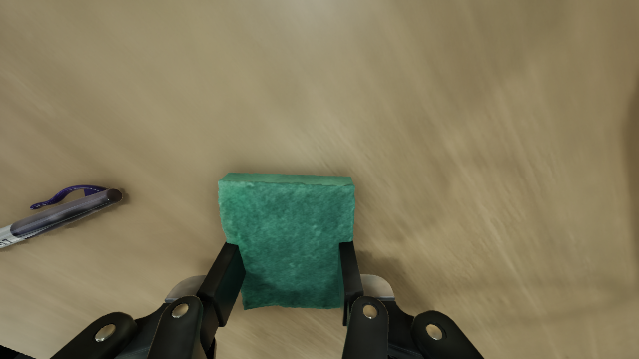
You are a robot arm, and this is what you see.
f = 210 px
Relative to the camera, pixel (x=491, y=155) sits at a depth of 9.4 cm.
Relative to the camera, the green sponge seen at (x=295, y=250) sits at a depth of 10.0 cm.
Relative to the camera, the gel pen seen at (x=4, y=236) sits at a depth of 10.2 cm.
Relative to the camera, pixel (x=467, y=137) sits at a depth of 9.0 cm.
Relative to the camera, pixel (x=83, y=159) sits at a depth of 9.5 cm.
Relative to the camera, pixel (x=619, y=72) sits at a depth of 8.0 cm.
